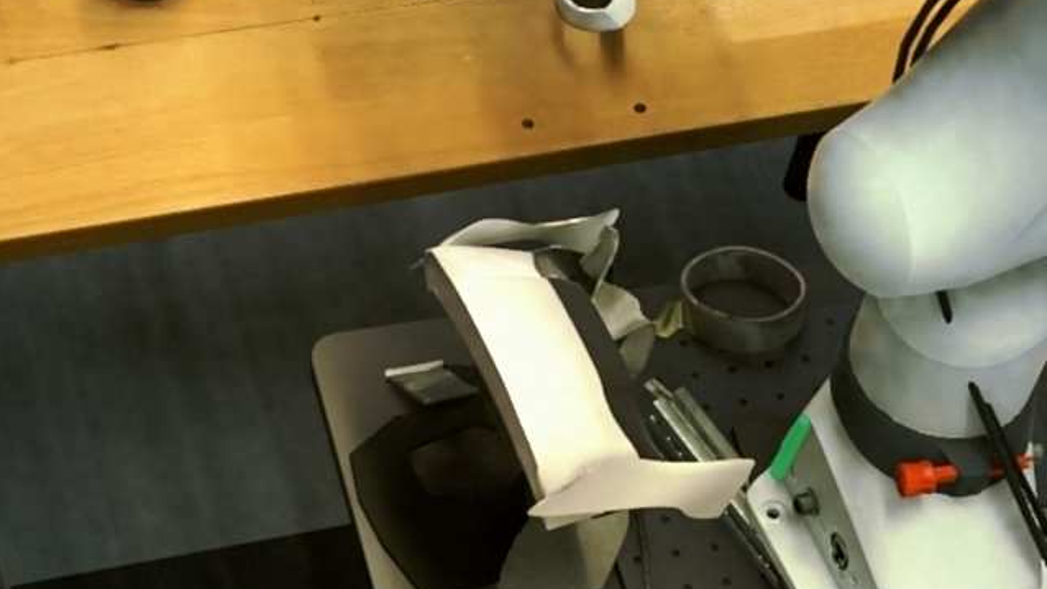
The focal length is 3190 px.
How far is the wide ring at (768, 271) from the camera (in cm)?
205.1
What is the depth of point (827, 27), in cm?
223.7
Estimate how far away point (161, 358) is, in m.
3.061
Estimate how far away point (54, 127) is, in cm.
211.2
